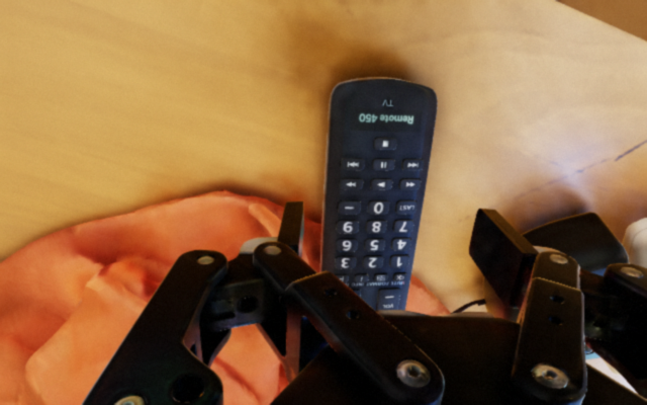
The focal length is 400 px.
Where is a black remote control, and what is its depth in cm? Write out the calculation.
Position in the image: (367, 186)
Opposite edges: (323, 185), (423, 199)
Apparent size = sqrt((423 - 323)^2 + (199 - 185)^2) = 101 px
True size: about 5.1 cm
Distance from the camera = focal length * true size / apparent size = 400 * 5.1 / 101 = 20.2 cm
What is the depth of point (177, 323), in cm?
8.7
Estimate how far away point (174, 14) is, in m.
0.174
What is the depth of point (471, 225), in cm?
24.2
